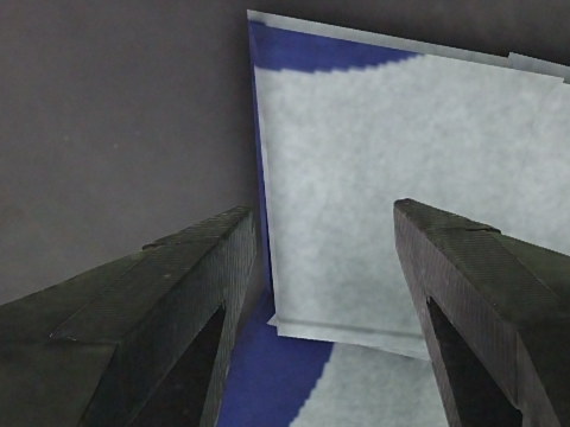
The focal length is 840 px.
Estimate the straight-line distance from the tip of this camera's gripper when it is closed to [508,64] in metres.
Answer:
0.079

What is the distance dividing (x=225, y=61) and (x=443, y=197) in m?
0.066

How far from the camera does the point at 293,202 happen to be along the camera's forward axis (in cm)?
21.4

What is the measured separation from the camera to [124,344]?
0.094 metres

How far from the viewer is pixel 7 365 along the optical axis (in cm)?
9.1

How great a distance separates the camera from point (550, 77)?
20.7 centimetres

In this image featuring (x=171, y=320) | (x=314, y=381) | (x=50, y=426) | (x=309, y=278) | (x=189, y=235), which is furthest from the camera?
(x=314, y=381)

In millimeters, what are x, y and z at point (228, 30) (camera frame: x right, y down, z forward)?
(-14, -45, 204)

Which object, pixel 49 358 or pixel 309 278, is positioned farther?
pixel 309 278

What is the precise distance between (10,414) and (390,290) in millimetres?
151

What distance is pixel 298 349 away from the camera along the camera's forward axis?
0.794ft

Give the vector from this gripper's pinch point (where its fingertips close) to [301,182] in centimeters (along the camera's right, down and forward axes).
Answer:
(-0.4, -0.9, 4.6)

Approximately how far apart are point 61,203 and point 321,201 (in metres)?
0.067

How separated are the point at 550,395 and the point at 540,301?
0.057ft

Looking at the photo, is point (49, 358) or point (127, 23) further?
point (127, 23)

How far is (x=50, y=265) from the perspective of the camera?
225mm

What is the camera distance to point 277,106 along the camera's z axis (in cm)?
20.4

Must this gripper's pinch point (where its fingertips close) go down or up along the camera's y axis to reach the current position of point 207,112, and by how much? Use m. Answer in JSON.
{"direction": "up", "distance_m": 0.026}

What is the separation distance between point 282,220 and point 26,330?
121 mm

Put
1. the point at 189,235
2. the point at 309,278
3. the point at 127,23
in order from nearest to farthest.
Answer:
1. the point at 189,235
2. the point at 127,23
3. the point at 309,278

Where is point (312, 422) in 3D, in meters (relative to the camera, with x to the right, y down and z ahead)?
(0.008, 0.064, 0.254)

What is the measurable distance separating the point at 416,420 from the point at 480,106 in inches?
4.16

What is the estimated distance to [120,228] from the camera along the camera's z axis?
224 mm

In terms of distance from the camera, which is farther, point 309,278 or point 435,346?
point 309,278

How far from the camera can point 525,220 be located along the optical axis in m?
0.220

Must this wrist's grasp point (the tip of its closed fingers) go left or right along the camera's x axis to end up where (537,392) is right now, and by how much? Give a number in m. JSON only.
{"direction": "right", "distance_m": 0.018}

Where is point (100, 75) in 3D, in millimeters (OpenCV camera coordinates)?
(-45, -34, 205)
